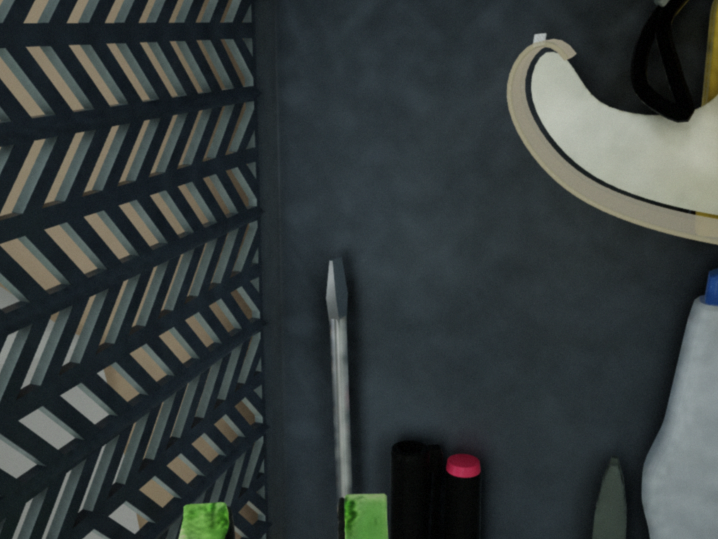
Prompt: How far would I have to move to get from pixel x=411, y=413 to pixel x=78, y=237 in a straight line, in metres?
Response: 0.114 m.

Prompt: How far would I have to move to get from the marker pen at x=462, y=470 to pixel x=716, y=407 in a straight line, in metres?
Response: 0.068 m.

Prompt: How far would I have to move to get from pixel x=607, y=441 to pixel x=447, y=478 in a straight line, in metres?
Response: 0.045 m.

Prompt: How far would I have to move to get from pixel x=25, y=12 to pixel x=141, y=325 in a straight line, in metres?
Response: 0.073 m.

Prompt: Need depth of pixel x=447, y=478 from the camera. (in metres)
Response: 0.230 m.

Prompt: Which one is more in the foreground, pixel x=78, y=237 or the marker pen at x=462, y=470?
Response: Pixel x=78, y=237.

